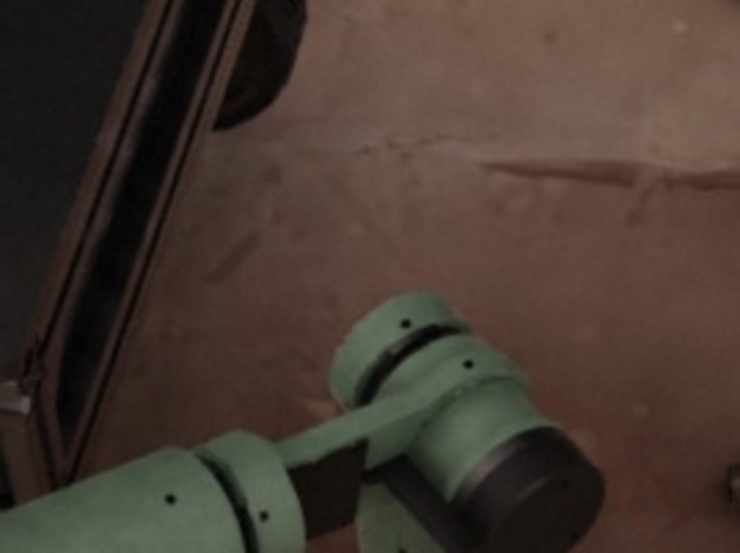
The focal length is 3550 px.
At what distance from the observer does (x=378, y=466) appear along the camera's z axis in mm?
1292

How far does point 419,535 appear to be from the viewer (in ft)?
4.55

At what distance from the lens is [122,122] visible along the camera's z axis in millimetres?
1425

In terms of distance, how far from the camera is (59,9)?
1.42 meters

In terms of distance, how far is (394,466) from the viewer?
129.2cm

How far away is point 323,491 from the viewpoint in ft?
4.20

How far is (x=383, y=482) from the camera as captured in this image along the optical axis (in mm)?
1293

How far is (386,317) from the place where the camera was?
1.32m
